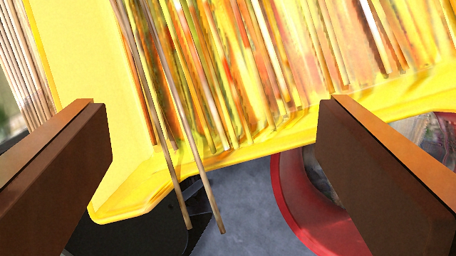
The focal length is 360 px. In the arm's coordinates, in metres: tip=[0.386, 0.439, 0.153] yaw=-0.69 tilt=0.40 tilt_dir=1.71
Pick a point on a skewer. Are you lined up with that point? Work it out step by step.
Skewer: pixel (194, 146)
Spot straight below the gripper: (276, 103)
Error right in the picture: about -0.037 m
Error up in the picture: about -0.020 m
Picture right, in the arm's axes = (cos(yaw), sin(yaw)) = (cos(-0.69), sin(-0.69)) = (0.771, -0.637)
Picture up, in the arm's axes = (-sin(yaw), cos(yaw)) = (0.637, 0.771)
Move = error right * picture right + error up * picture up = -0.037 * (0.771, -0.637) + (-0.020) * (0.637, 0.771) = (-0.041, 0.008) m
New position = tip + move = (0.386, 0.439) + (-0.041, 0.008) = (0.345, 0.447) m
Distance to move = sqrt((-0.041)^2 + 0.008^2) = 0.042 m
Lined up (within 0.02 m)? 0.042 >= 0.02, so no
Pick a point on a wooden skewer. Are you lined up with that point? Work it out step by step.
Wooden skewer: pixel (122, 13)
Spot straight below the gripper: (276, 103)
Error right in the picture: about -0.072 m
Error up in the picture: about 0.047 m
Picture right, in the arm's axes = (cos(yaw), sin(yaw)) = (cos(-0.69), sin(-0.69)) = (0.771, -0.637)
Picture up, in the arm's axes = (-sin(yaw), cos(yaw)) = (0.637, 0.771)
Move = error right * picture right + error up * picture up = -0.072 * (0.771, -0.637) + 0.047 * (0.637, 0.771) = (-0.026, 0.082) m
New position = tip + move = (0.386, 0.439) + (-0.026, 0.082) = (0.360, 0.521) m
Distance to move = sqrt((-0.026)^2 + 0.082^2) = 0.086 m
Lined up (within 0.02 m)? 0.086 >= 0.02, so no
